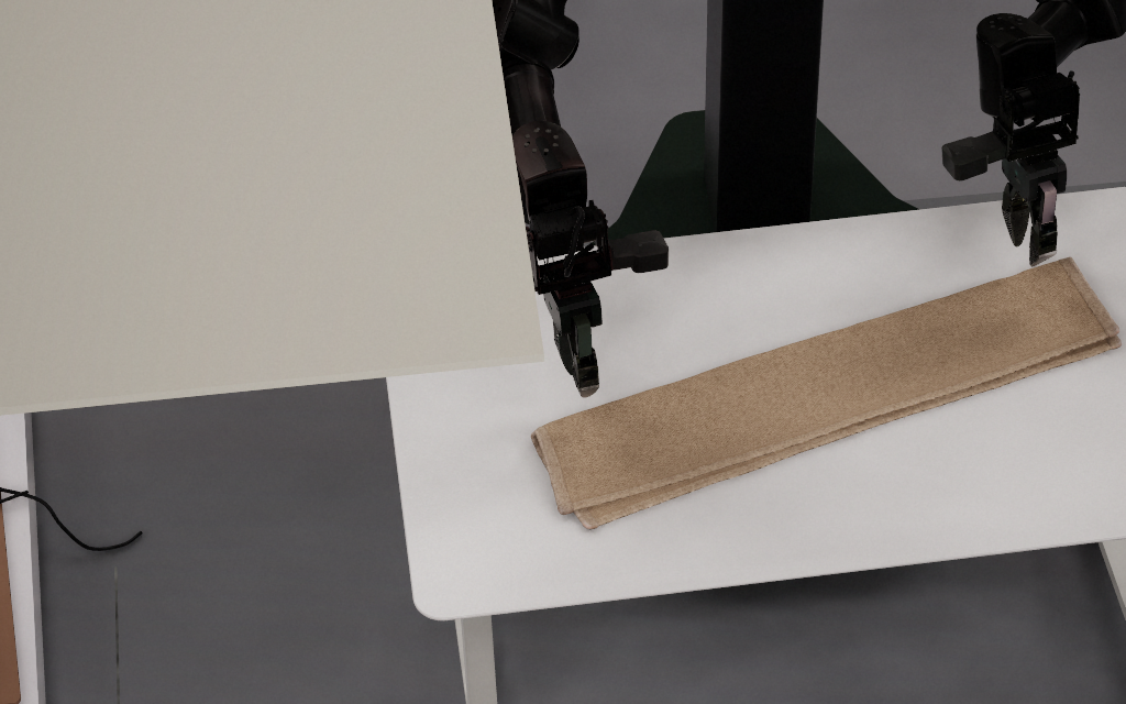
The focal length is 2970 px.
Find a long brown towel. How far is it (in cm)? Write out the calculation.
Position in the image: (584, 461)
Edges: (550, 482), (1096, 294)
Size in pixels = √((1096 - 550)² + (482 - 294)²) = 577 px
Actual size ≈ 79.1 cm
Depth = focal length · actual size / size in pixels = 2970 · 79.1 / 577 = 407.2 cm
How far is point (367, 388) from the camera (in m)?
4.96
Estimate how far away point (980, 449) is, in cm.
383.3
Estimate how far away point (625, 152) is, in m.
5.31
